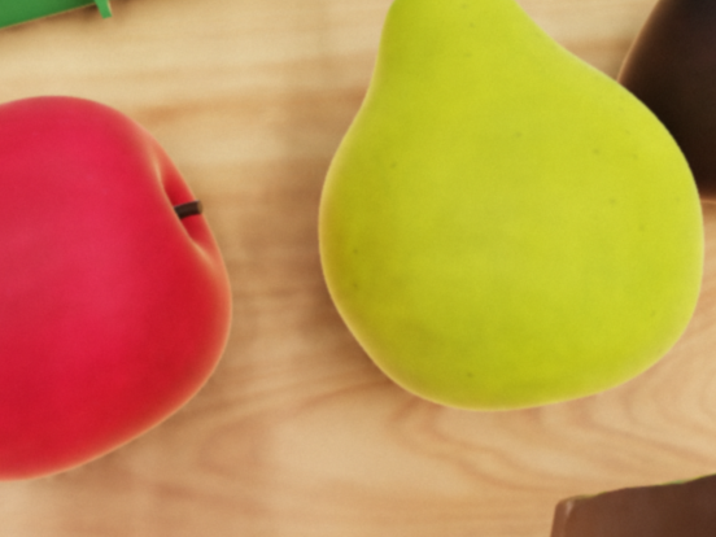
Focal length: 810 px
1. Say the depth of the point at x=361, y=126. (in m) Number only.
0.14
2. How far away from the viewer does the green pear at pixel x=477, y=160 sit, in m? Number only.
0.13
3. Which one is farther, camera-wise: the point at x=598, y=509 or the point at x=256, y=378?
point at x=256, y=378
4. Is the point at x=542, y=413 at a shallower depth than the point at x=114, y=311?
no
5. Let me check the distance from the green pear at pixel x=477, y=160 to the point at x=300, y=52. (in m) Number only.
0.10
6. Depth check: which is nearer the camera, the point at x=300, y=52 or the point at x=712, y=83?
point at x=712, y=83
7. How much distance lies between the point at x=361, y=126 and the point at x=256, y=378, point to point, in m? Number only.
0.07
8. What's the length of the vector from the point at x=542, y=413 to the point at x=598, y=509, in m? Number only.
0.11
